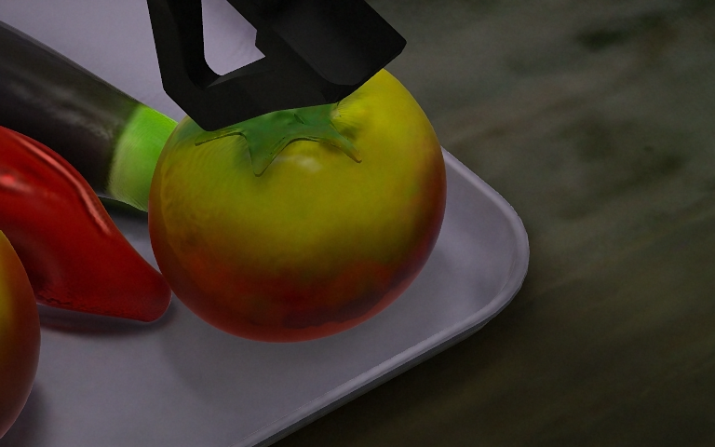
Find the distance between pixel (85, 259) and the camera.
1) 34cm
2) 68cm
3) 279cm
4) 138cm
Answer:
2)
What depth would a depth sensor at the camera report for pixel (166, 169)?
1) 7cm
2) 15cm
3) 32cm
4) 66cm
Answer:
4)
Give the depth of pixel (259, 277) relative to the camera.
1) 65cm
2) 35cm
Answer:
1)
Depth estimate for pixel (399, 90), please.
1) 18cm
2) 67cm
3) 35cm
Answer:
2)
